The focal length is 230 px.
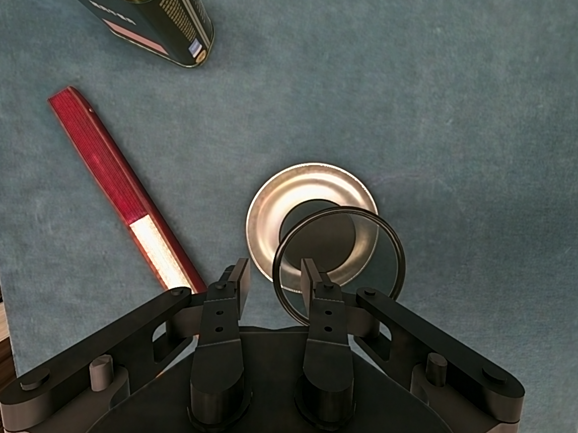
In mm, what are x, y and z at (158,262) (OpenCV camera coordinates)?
(-133, 46, 229)

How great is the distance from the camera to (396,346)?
8.8 centimetres

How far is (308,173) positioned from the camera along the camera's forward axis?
0.768 feet

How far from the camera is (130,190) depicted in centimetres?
21.9

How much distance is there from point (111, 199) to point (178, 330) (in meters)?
0.186

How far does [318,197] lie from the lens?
0.244 metres

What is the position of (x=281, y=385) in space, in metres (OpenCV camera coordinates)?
(-0.002, 0.044, 0.061)

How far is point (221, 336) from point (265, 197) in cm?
17.5

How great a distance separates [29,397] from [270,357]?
58 mm

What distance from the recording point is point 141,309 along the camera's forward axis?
0.090m

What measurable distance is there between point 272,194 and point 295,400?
0.638 feet

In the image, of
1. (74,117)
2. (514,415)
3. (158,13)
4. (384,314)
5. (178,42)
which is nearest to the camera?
(514,415)

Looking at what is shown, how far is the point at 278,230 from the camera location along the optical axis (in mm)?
248

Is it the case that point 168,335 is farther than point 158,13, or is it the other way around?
point 158,13

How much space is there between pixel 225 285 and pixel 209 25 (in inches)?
9.12

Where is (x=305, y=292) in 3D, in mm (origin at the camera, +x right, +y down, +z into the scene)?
(10, 45, 137)

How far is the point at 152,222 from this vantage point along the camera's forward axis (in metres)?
0.225

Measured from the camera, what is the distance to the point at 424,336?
0.263 ft

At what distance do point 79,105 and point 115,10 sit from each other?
0.333 feet

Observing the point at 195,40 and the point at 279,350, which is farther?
the point at 195,40

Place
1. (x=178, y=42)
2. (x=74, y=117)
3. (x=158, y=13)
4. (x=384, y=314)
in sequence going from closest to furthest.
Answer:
(x=384, y=314)
(x=158, y=13)
(x=178, y=42)
(x=74, y=117)

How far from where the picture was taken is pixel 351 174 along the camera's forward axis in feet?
0.751

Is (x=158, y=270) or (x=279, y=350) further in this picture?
(x=158, y=270)
